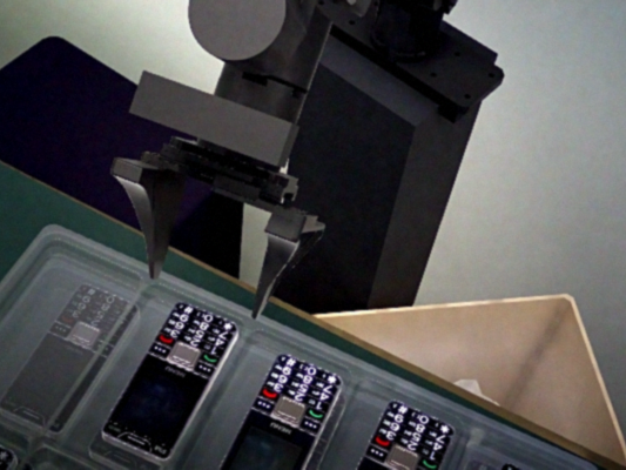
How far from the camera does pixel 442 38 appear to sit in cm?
100.0

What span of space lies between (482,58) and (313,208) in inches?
10.71

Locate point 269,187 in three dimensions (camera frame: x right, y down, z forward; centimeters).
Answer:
(-2.6, -2.9, 61.3)

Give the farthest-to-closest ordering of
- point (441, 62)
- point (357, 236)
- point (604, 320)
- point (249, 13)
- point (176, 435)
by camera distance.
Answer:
point (604, 320) > point (357, 236) > point (441, 62) > point (176, 435) > point (249, 13)

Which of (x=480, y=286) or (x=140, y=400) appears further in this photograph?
(x=480, y=286)

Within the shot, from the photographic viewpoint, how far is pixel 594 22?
223.3 centimetres

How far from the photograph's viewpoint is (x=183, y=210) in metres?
1.339

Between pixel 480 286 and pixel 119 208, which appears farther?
pixel 480 286

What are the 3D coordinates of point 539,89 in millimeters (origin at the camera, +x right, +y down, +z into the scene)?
(465, -298, 2091)

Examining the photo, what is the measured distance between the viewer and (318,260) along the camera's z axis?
1.212 metres

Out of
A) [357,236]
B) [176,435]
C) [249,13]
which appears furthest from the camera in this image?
[357,236]

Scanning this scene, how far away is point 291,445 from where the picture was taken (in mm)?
685

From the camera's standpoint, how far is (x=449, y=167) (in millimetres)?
1128

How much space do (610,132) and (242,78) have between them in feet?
5.083

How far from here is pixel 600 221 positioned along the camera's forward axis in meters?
1.899

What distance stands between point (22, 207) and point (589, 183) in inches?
53.08

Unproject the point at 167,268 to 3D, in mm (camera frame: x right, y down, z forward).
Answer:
(-119, 27, 826)

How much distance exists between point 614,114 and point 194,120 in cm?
166.2

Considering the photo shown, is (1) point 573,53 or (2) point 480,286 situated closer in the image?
(2) point 480,286

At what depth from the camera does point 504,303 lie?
123.1 centimetres

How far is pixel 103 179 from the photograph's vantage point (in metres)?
1.357

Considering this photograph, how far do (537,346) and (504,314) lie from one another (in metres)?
0.116

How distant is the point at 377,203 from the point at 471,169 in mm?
913
